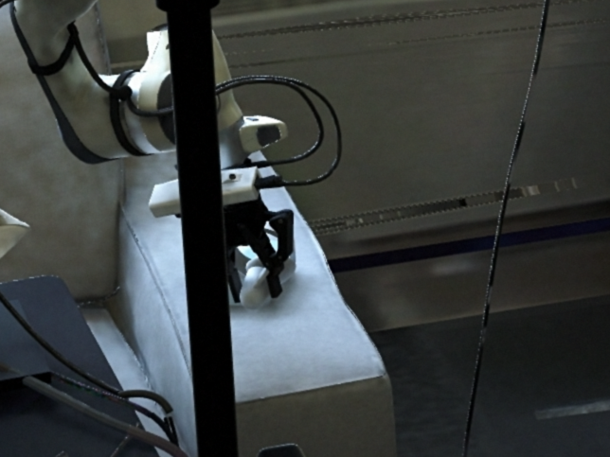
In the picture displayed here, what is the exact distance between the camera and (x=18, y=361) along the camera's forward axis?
8.118 feet

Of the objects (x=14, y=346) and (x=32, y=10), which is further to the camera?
(x=32, y=10)

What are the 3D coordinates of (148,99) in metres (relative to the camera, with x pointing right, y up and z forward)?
(-0.178, 0.146, 2.811)

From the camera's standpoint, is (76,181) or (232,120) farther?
(76,181)

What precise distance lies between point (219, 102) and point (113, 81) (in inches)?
4.93

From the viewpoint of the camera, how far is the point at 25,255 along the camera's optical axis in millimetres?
3451

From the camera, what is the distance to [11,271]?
3.450m

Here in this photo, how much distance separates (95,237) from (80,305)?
10.4cm

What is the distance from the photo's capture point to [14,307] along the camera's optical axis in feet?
8.473

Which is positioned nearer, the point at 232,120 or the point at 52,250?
the point at 232,120

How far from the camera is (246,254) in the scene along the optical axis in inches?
127.77

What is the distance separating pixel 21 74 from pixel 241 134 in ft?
2.051

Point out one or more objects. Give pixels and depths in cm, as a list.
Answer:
- thick cable [98, 414]: 239.7 cm

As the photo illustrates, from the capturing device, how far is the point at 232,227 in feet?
9.768

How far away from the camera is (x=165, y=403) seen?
8.090 feet

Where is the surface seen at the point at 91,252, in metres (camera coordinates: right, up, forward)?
(-0.300, -0.033, 3.482)

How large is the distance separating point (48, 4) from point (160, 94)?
0.185m

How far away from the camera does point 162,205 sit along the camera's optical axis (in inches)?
113.71
